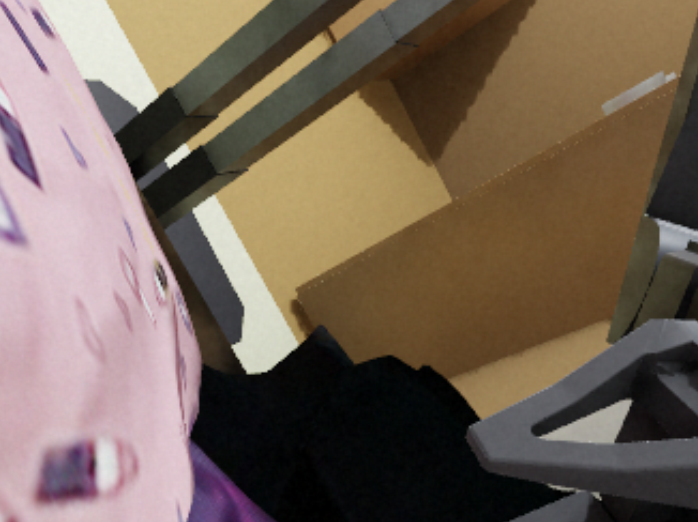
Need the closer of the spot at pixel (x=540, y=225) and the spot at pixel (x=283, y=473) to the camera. The spot at pixel (x=283, y=473)
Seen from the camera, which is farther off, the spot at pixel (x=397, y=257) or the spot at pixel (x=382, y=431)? The spot at pixel (x=397, y=257)
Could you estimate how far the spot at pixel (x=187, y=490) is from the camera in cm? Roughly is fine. ~18 centimetres
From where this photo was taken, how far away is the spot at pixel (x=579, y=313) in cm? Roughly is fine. ~167 centimetres
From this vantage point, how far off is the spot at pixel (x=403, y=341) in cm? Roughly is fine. ~190 centimetres
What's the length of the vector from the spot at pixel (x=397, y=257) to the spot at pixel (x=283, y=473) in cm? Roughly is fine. ~151 centimetres
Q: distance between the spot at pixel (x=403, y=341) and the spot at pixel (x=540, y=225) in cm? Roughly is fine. ~50 centimetres
